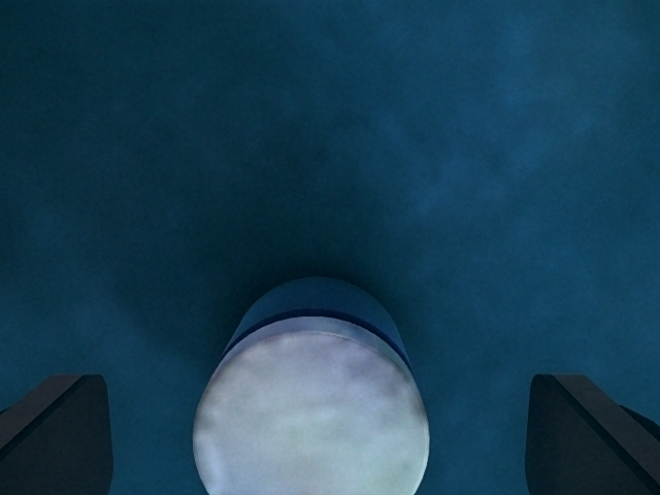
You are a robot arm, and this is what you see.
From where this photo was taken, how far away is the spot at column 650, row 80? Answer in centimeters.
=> About 11.1cm from the camera.
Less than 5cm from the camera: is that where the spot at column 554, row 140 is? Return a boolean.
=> False
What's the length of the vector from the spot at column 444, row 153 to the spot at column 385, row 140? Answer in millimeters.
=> That's roughly 13mm.
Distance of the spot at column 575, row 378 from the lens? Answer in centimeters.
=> Close to 8.1cm.
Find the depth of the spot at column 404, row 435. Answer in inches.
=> Close to 3.4in.
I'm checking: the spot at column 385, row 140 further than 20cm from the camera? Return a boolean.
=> False
